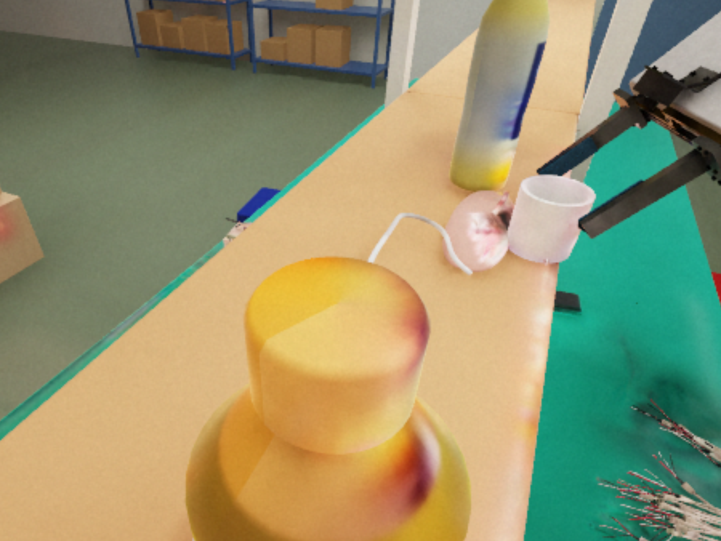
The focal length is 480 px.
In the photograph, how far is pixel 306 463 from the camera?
88mm

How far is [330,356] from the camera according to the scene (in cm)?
7.4

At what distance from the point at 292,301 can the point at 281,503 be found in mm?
40

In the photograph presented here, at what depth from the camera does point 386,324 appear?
81 millimetres

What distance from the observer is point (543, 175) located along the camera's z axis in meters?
0.493

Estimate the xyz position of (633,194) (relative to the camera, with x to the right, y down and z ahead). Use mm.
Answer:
(215, -59, 413)

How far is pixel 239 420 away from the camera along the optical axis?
0.101 meters

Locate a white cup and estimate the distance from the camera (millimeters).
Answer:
(540,221), 456 millimeters

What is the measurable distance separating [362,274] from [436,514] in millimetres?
53

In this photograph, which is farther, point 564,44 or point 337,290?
point 564,44

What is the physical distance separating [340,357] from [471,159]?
1.737 ft

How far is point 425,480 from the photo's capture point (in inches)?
3.86

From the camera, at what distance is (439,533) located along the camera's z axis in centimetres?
9.8

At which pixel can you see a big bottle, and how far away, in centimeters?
[497,48], 50.6 centimeters

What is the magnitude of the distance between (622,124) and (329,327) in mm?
504

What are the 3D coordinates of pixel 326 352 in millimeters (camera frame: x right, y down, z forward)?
(-6, 13, 74)

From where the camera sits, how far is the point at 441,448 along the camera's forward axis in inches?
4.27

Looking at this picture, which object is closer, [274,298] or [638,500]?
[274,298]

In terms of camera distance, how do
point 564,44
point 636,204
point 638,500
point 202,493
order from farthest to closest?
1. point 564,44
2. point 638,500
3. point 636,204
4. point 202,493
